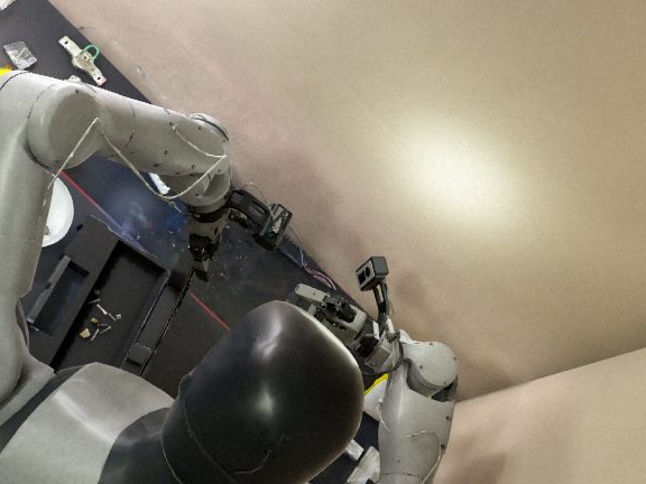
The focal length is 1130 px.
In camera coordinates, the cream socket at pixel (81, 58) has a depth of 1.99 m.
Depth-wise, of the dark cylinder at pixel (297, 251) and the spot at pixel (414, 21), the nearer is the spot at pixel (414, 21).
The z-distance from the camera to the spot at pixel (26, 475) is 1.24 m.
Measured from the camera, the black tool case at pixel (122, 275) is 1.93 m away.
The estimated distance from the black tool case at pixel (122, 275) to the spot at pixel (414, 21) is 0.68 m.
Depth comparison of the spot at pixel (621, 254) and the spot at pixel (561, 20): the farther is the spot at pixel (621, 254).
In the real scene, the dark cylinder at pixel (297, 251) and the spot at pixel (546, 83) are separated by 0.71 m, point to point.
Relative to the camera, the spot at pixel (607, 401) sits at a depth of 1.78 m.
